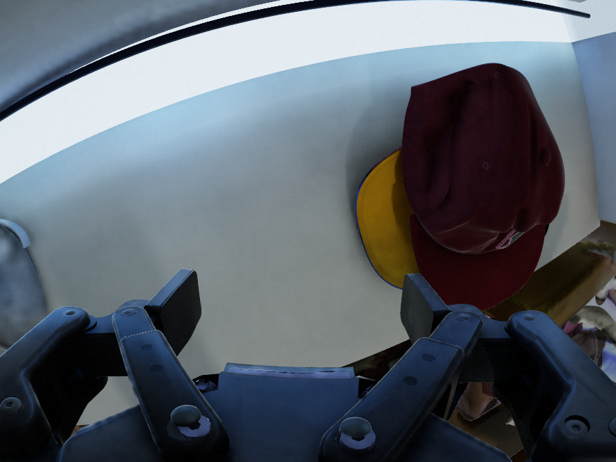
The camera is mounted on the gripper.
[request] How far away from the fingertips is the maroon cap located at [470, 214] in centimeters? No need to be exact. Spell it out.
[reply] fourteen centimetres
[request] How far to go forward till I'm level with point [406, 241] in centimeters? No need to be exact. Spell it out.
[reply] nineteen centimetres
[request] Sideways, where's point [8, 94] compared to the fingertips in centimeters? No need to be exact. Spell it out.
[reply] left twenty-seven centimetres
